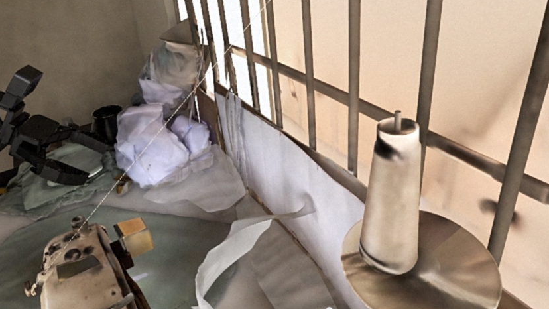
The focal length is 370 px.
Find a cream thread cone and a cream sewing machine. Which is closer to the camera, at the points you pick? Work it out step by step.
Cream thread cone: at (395, 176), depth ≈ 28.0 cm
Cream sewing machine: at (109, 296), depth ≈ 42.0 cm
Comparison: 28.0 < 42.0
Answer: cream thread cone
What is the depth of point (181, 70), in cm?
101.7
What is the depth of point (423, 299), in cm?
30.0
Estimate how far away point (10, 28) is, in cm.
122.6
